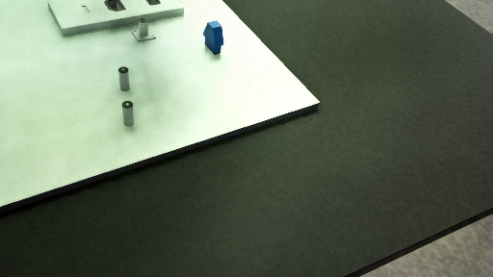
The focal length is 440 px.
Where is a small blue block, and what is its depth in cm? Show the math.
Pixel: (213, 42)
Edges: (211, 21), (215, 54)
Span in the image = sqrt((215 - 211)**2 + (54 - 21)**2) = 33 px
Real span ~ 2.9 cm
Depth = focal length * real span / span in the image = 440 * 2.9 / 33 = 38.7 cm
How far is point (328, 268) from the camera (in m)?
0.27
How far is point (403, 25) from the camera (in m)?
0.49
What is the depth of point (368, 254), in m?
0.28
